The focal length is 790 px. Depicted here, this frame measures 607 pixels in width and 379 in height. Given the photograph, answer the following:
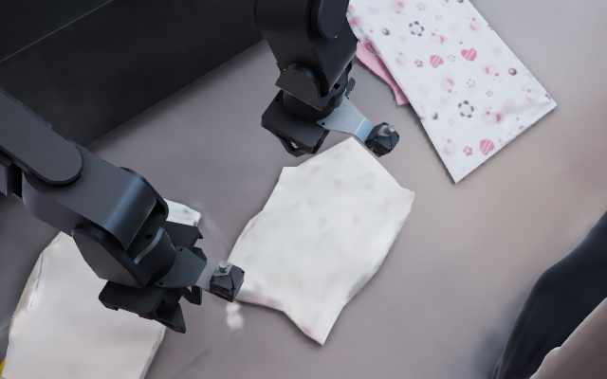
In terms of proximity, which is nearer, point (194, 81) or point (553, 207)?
point (553, 207)

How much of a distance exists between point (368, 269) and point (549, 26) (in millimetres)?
456

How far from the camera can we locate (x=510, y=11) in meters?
1.122

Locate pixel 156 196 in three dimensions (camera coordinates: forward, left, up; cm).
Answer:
(72.3, 13.5, -0.7)

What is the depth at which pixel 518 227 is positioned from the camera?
3.192ft

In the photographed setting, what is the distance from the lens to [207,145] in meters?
1.031

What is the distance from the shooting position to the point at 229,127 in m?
1.043

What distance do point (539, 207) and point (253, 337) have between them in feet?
1.280

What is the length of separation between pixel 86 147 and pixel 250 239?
0.260m

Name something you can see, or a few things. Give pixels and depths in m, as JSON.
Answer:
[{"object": "folded white garment", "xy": [307, 234], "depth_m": 0.959}]

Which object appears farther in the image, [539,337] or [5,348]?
[5,348]

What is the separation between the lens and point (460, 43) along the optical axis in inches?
42.97

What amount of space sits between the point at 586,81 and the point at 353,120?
406 millimetres

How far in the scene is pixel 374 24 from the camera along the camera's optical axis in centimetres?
110.3

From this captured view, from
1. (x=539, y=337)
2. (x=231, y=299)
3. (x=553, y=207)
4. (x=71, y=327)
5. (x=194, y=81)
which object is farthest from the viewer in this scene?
(x=194, y=81)

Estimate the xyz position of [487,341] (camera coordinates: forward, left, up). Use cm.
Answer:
(90.9, -21.2, -17.6)

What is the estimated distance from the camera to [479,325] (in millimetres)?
918

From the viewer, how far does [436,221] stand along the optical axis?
0.978m
